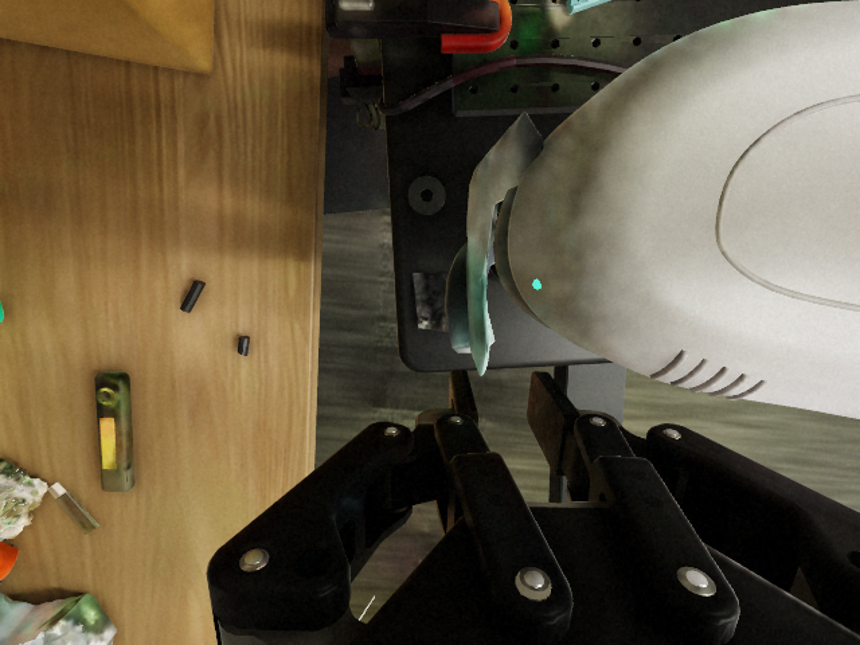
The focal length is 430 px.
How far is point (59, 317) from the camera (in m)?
0.37
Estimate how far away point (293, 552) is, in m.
0.07
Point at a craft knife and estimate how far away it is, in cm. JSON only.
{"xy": [113, 476], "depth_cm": 38.1}
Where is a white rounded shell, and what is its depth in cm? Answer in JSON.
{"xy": [731, 155], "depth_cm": 9.1}
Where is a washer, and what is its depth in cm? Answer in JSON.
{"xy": [414, 188], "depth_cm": 28.0}
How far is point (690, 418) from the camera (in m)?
1.17
